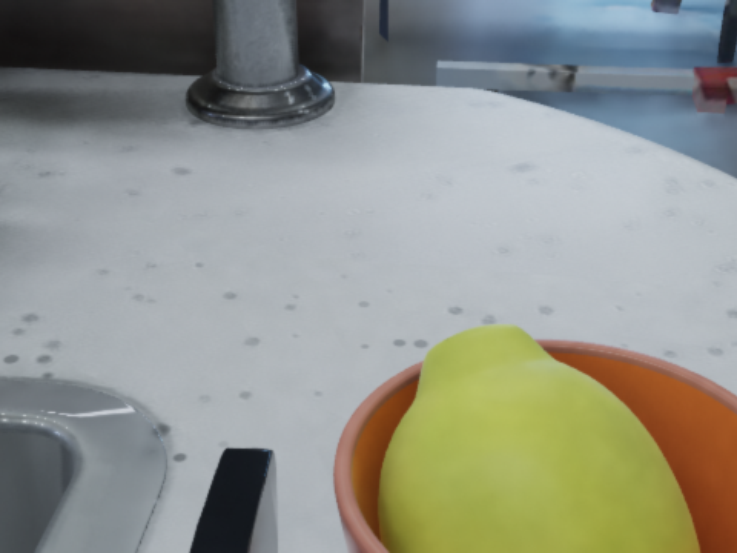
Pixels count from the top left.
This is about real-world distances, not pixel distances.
[INFO] d(pixel (470,357), pixel (653,418)): 0.033 metres
[INFO] pixel (478,389) camera depth: 0.145 metres
[INFO] pixel (252,518) camera depth: 0.132 metres
[INFO] shallower of pixel (392,46) and pixel (467,449): pixel (467,449)
